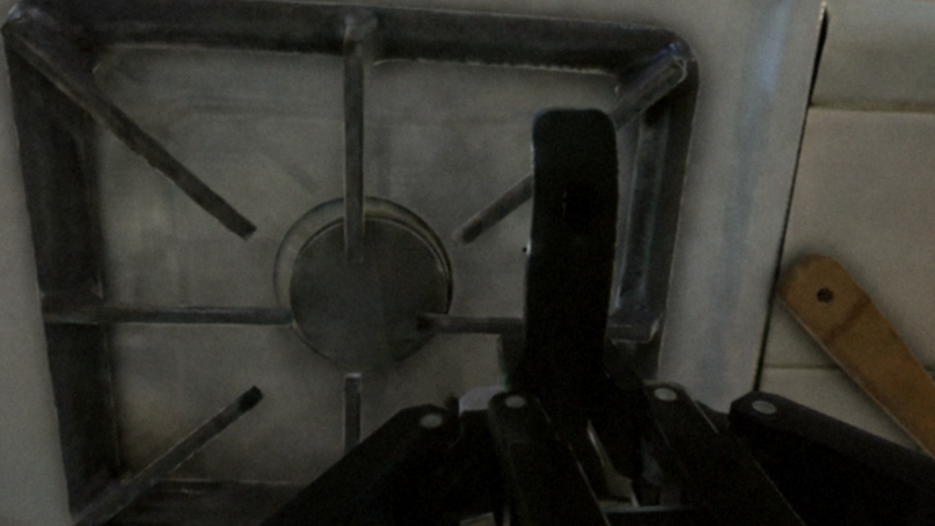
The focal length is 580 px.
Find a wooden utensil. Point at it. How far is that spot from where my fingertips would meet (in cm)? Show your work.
Where the fingertips would meet: at (552, 367), depth ~ 16.9 cm
Wooden utensil: at (918, 404), depth ~ 25.5 cm
Forward = object depth - fingertip depth = 25.5 - 16.9 = 8.6 cm
Right of the fingertips ~ 17.5 cm
Down from the fingertips ~ 3.4 cm
Straight-line distance = sqrt(forward**2 + right**2 + down**2) = sqrt(8.6**2 + 17.5**2 + 3.4**2) = 19.8 cm
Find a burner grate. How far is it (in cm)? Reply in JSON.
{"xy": [65, 248], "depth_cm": 23.4}
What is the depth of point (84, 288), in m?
0.237
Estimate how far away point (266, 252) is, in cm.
27.5
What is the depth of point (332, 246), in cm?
24.2
